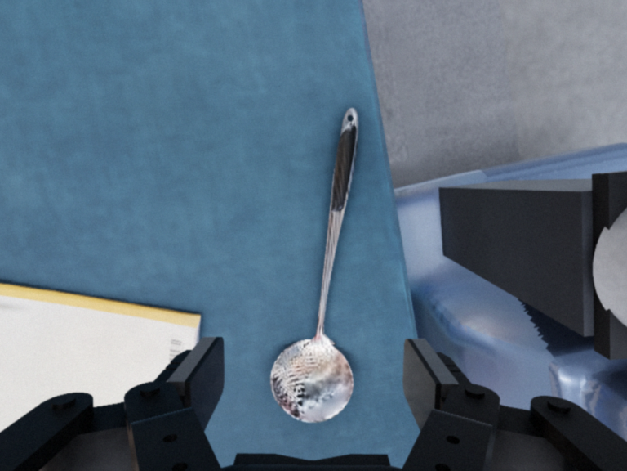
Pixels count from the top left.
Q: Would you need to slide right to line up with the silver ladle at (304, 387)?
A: Nope.
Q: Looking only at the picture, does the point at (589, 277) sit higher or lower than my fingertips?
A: Higher.
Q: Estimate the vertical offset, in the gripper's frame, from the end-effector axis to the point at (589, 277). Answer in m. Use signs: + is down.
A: 0.017
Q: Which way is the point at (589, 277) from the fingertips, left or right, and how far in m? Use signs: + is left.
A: -0.260
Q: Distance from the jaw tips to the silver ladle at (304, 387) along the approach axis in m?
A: 0.204
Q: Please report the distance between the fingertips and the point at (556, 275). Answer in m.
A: 0.366
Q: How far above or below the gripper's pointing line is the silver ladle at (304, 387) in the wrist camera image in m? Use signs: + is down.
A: 0.117
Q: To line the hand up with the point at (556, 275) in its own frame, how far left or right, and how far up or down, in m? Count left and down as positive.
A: [-0.254, 0.024]
